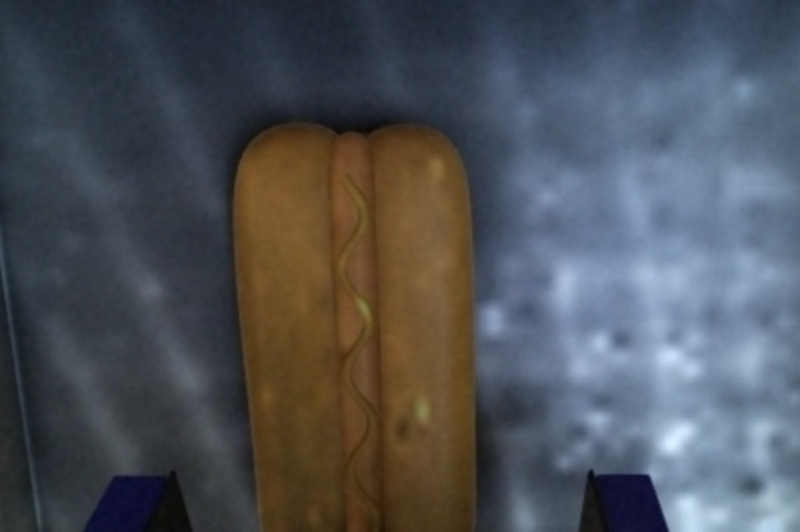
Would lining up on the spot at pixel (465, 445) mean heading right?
Yes.

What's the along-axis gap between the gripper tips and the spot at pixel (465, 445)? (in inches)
0.5 inches.

